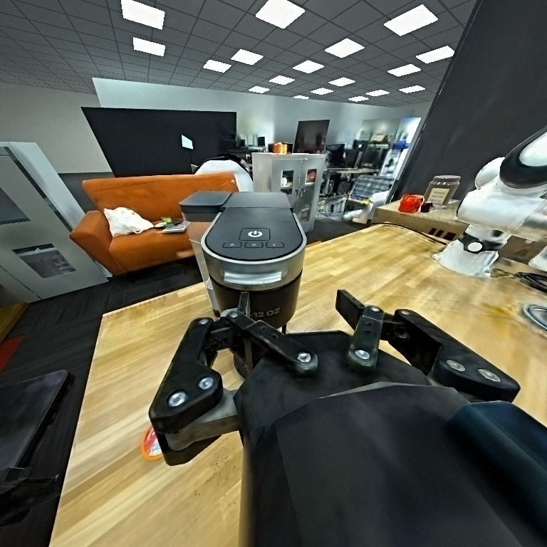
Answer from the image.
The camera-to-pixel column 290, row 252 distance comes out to 159 mm.
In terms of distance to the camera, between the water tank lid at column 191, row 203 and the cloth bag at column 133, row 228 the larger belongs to the cloth bag.
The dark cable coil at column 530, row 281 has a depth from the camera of 606 mm.
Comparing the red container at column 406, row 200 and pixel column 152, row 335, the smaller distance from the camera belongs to pixel column 152, row 335.
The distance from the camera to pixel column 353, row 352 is 73 mm.
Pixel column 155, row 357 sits 372 mm from the camera.
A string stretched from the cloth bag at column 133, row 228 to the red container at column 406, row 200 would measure 2266 mm.
